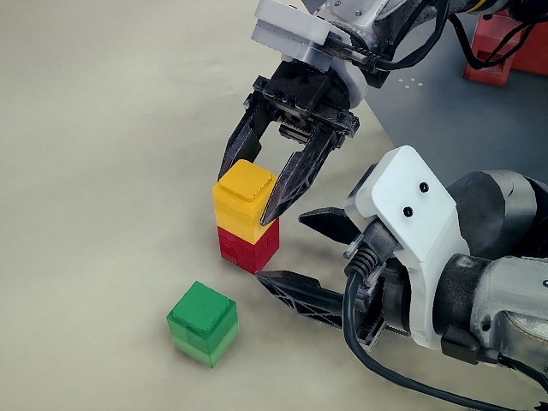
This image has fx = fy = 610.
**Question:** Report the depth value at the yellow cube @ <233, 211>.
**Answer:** 40.1 centimetres

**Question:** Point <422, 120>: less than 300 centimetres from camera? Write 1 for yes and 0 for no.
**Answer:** 1

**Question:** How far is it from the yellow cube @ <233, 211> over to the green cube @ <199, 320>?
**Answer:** 7.4 centimetres

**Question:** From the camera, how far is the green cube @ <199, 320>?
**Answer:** 37.3 centimetres

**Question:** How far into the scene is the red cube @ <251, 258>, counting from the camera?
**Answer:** 43.0 centimetres

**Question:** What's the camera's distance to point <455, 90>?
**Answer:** 177.1 centimetres

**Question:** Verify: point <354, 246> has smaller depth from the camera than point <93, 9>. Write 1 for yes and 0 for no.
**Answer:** 1

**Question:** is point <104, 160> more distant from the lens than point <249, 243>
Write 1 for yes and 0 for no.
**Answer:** 1

